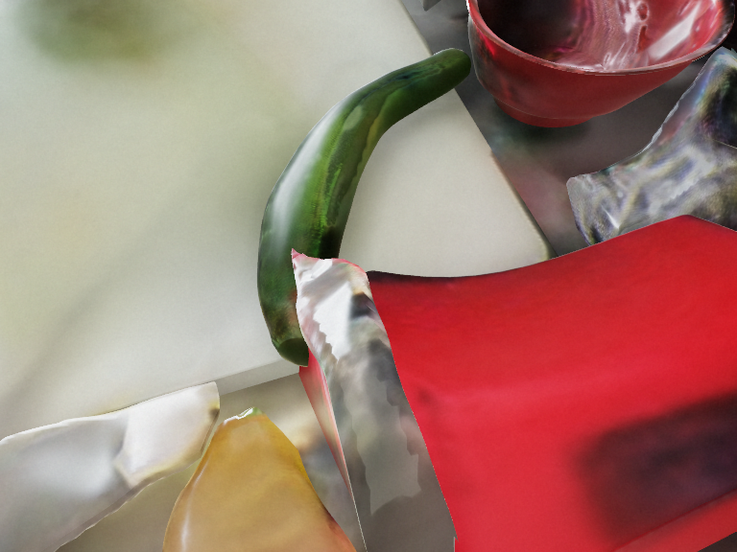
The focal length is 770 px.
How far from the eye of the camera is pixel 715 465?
0.297 meters

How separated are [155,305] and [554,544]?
0.281 m

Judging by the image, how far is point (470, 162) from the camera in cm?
51.9

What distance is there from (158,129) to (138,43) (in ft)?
0.331

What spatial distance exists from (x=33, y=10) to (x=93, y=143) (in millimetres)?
175

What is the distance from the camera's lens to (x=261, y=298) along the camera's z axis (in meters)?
0.431

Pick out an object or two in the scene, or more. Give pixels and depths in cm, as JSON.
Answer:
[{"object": "green cucumber", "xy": [296, 215], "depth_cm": 44.4}]

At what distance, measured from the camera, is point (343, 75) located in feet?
1.884

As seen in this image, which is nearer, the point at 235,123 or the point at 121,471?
the point at 121,471

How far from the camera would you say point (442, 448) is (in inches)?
12.42

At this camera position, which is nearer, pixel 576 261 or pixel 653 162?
pixel 576 261

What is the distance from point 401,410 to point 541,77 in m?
0.279

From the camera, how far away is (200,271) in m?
0.476

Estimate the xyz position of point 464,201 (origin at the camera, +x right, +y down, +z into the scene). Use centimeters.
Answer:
(6.3, -4.8, 50.0)

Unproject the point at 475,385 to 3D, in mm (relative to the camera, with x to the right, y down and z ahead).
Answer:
(49, 50, 349)

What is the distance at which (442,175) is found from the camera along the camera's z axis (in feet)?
1.684

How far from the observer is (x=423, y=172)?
516 millimetres

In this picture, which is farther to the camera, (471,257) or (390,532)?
(471,257)
